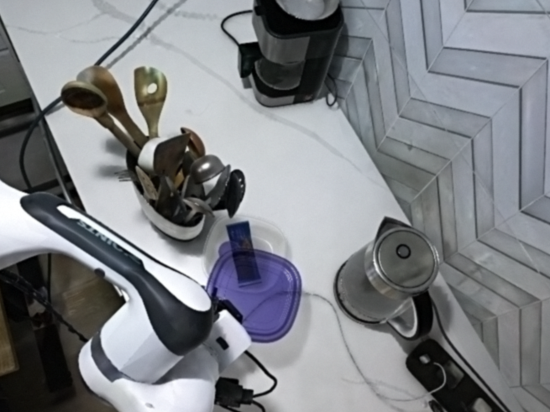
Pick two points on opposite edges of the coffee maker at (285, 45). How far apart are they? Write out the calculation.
Real size ~ 16.2 cm
Edges: (258, 43), (334, 49)
Size in the image = sqrt((334 - 258)**2 + (49 - 43)**2) = 76 px
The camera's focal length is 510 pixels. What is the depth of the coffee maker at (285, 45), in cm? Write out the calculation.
Distance = focal length * real size / size in the image = 510 * 16.2 / 76 = 108.7 cm
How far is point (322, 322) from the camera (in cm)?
107.7
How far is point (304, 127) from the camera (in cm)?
123.3
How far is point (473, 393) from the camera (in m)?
1.05
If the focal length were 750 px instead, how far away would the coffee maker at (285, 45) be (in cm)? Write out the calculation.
Distance = focal length * real size / size in the image = 750 * 16.2 / 76 = 159.9 cm
